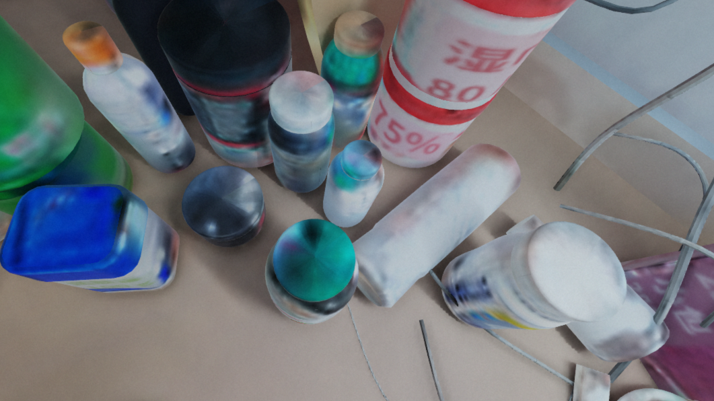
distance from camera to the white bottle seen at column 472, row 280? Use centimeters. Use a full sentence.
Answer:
The z-distance from the camera to the white bottle seen at column 472, row 280 is 20.7cm.
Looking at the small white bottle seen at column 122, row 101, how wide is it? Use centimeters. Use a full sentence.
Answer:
The estimated width of the small white bottle seen at column 122, row 101 is 4.6cm.
